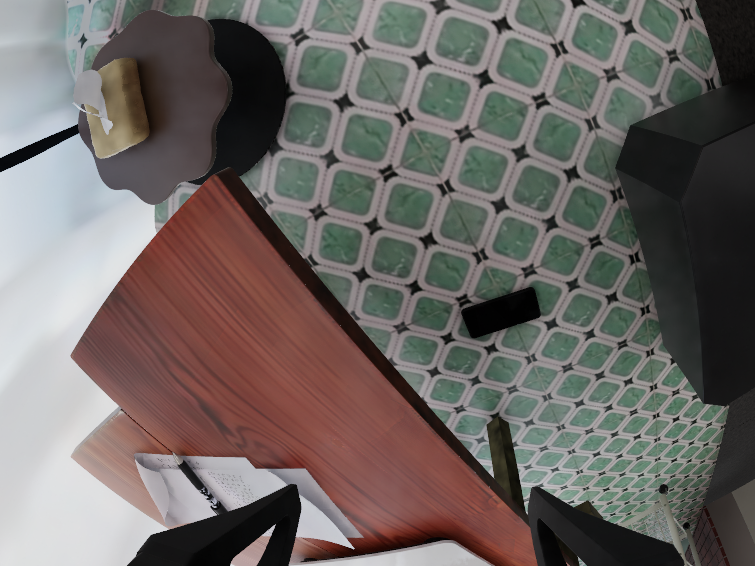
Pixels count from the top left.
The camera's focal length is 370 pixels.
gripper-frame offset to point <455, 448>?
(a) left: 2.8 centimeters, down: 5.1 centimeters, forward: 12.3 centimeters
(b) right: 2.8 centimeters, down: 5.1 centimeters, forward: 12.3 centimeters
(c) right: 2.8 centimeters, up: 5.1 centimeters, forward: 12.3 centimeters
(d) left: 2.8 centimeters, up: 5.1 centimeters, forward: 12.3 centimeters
(b) right: 2.8 centimeters, down: 5.1 centimeters, forward: 12.3 centimeters
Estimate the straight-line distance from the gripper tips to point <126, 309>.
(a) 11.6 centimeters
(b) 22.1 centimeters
(b) 22.1 centimeters
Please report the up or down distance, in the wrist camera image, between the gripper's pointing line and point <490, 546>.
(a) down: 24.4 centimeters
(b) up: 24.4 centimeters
(a) down: 24.4 centimeters
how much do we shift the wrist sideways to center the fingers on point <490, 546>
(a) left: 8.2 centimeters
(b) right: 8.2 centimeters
(b) right: 8.2 centimeters
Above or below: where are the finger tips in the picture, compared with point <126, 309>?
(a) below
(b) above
(a) below
